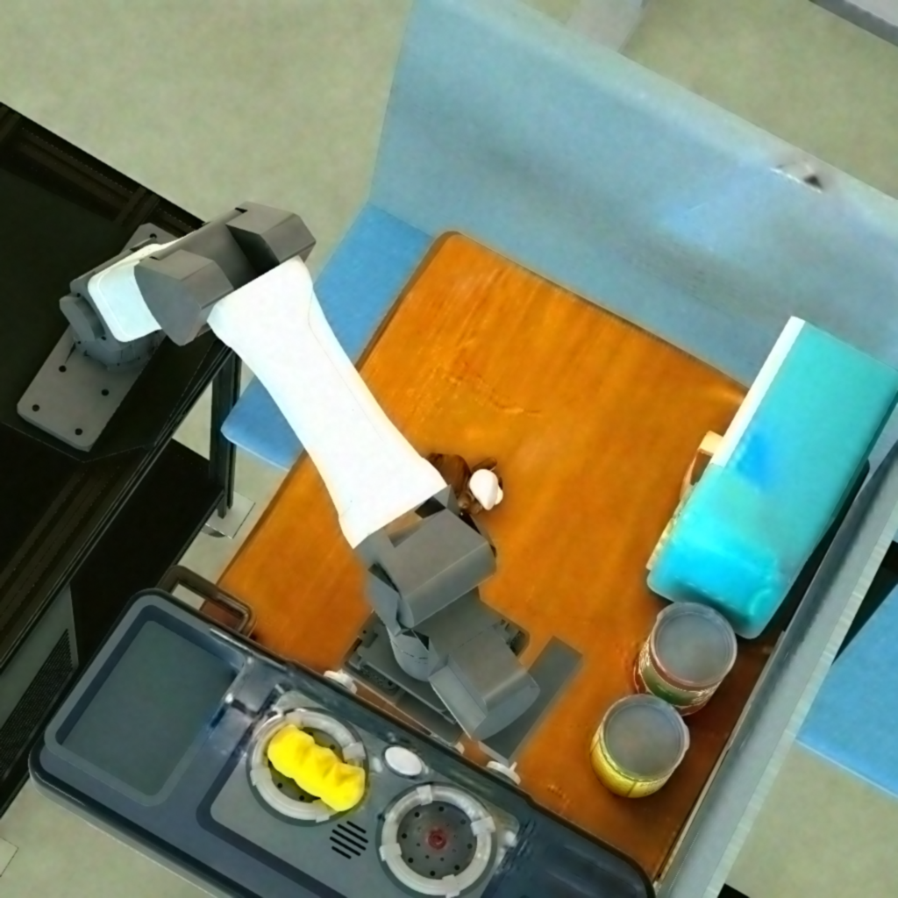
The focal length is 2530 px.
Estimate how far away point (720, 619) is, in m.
1.950
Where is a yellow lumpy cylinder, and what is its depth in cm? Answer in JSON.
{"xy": [317, 771], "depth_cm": 188.1}
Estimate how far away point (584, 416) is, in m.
2.093
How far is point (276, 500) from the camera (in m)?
2.037
